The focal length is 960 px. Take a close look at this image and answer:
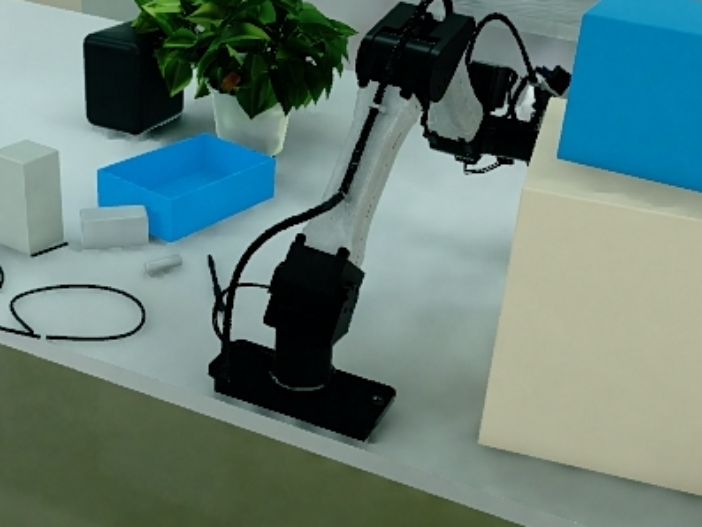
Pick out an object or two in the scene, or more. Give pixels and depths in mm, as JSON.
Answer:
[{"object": "blue box", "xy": [230, 186], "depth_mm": 1425}, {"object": "pale carton", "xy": [18, 179], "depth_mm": 1247}, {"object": "beige box", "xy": [651, 372], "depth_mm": 923}, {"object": "potted green plant", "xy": [262, 76], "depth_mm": 1568}, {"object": "small light-grey block", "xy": [131, 227], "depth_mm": 1327}]

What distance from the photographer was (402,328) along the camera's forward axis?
47.58 inches

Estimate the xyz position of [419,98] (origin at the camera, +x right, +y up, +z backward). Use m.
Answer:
(0.075, 0.179, -1.025)

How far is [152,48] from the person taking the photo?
1654 millimetres

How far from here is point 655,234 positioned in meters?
0.861

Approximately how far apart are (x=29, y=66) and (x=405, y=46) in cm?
123.6

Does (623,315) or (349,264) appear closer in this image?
(623,315)

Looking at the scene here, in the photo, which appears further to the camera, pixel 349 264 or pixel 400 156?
pixel 400 156

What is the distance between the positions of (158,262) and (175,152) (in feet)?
0.981

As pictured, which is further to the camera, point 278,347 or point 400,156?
point 400,156

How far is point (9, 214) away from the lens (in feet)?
4.207

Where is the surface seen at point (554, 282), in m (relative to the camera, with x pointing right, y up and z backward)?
(0.195, -0.018, -0.909)

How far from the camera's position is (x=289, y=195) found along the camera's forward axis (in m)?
1.536

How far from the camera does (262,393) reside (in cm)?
103.1

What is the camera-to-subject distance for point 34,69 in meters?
1.984

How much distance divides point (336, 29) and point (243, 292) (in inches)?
24.09

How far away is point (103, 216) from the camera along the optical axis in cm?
131.5

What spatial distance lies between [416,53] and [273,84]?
0.545 metres
